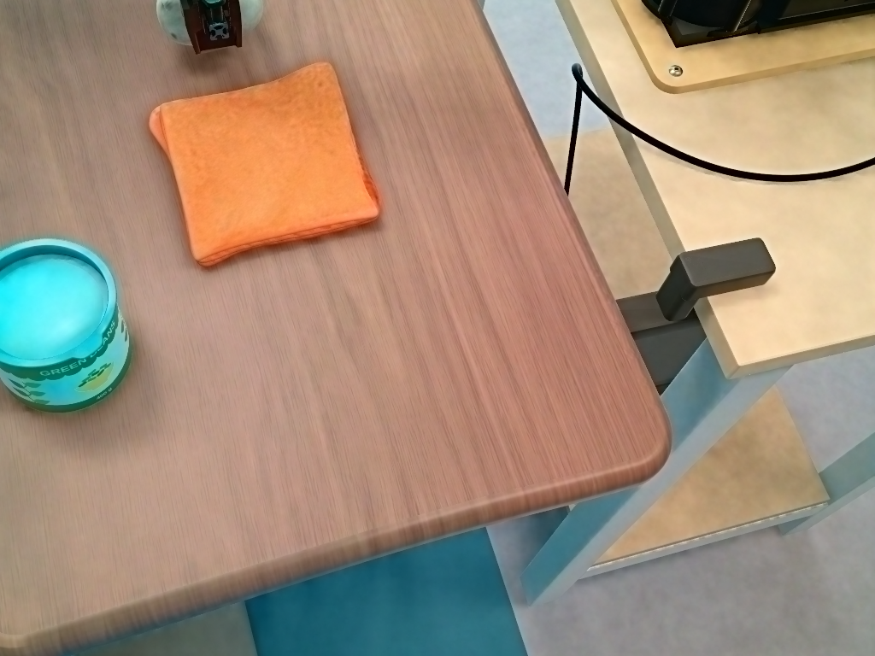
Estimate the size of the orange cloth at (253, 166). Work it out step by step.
Physical size: about 10.1 cm
Opposite edges: (177, 187), (355, 139)
Apparent size = sqrt((355 - 177)^2 + (187 - 139)^2) = 184 px
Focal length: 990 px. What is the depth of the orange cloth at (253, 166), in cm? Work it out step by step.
Depth = focal length * physical size / apparent size = 990 * 10.1 / 184 = 54.3 cm
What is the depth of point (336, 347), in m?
0.509
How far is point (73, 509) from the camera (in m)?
0.455
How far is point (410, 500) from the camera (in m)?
0.475
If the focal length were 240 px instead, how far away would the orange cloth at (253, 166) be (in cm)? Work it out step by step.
Depth = focal length * physical size / apparent size = 240 * 10.1 / 184 = 13.2 cm
